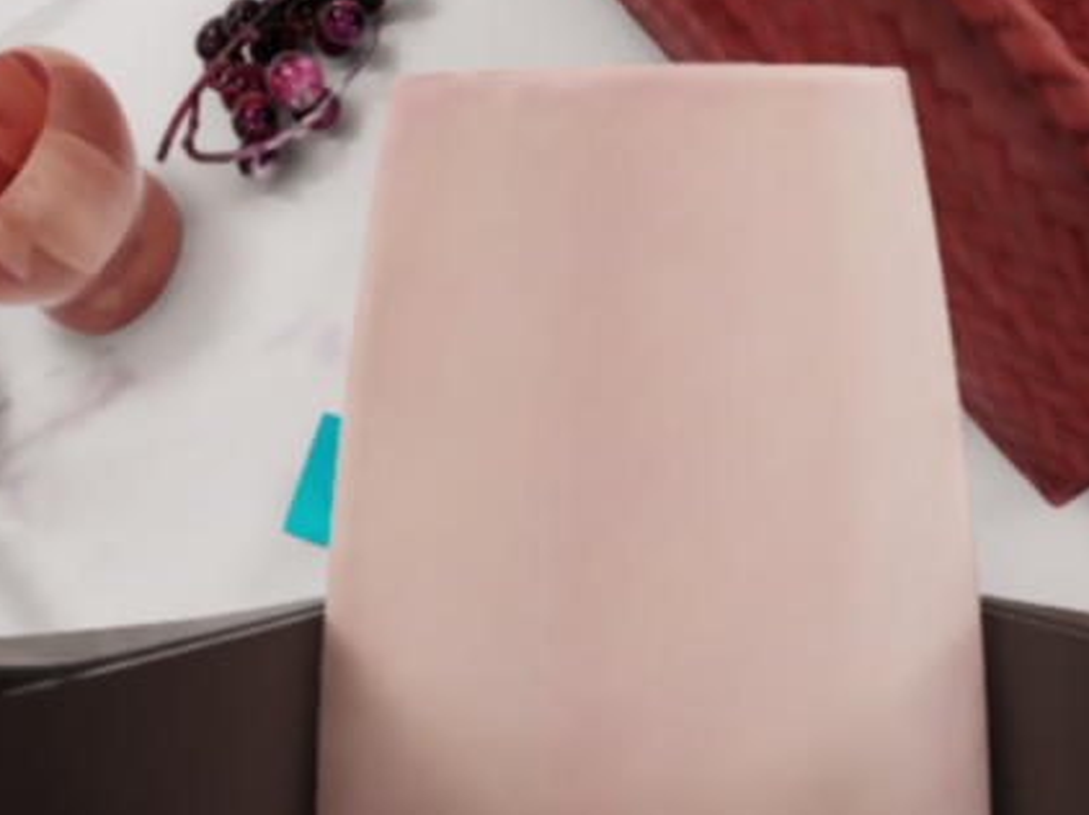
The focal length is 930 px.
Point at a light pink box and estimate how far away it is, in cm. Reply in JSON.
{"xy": [677, 744], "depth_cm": 7.5}
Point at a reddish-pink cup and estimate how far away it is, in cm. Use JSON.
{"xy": [29, 233], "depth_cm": 25.0}
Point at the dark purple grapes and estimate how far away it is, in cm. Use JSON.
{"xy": [277, 24], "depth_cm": 35.1}
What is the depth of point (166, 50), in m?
0.377
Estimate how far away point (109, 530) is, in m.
0.307
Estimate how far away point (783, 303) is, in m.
0.091
